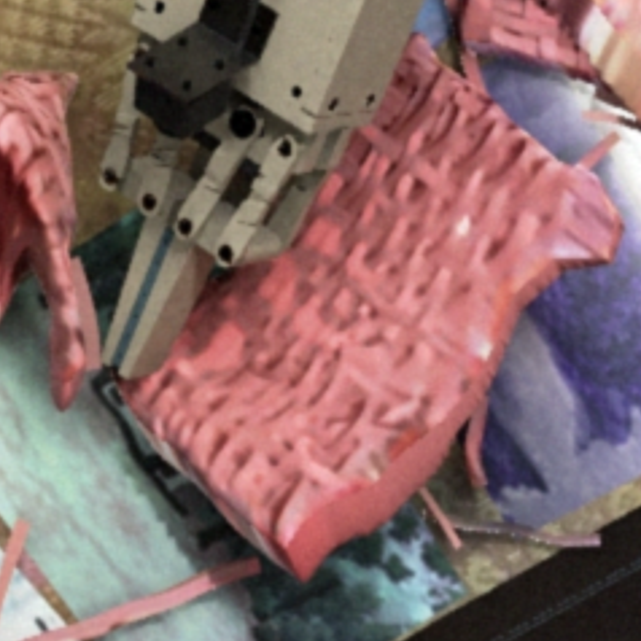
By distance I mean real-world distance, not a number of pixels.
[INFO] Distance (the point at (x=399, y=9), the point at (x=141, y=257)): 13 centimeters
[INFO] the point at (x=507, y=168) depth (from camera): 114 centimeters
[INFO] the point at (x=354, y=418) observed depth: 114 centimeters
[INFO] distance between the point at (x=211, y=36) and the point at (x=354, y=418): 15 centimeters
